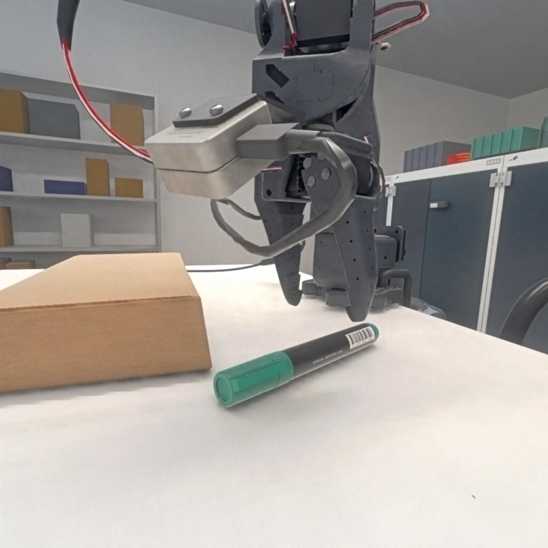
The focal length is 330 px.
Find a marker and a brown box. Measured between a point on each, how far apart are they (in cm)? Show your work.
Marker: pixel (340, 347), depth ≈ 20.9 cm
Brown box: pixel (128, 309), depth ≈ 17.6 cm
Gap in the image plane ≈ 12.2 cm
Depth gap = 20.9 - 17.6 = 3.3 cm
Distance = sqrt(gap in the image plane^2 + depth gap^2) = sqrt(12.2^2 + 3.3^2) = 12.6 cm
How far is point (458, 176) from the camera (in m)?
1.786
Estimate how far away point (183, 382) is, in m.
0.182
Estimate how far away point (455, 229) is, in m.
1.813
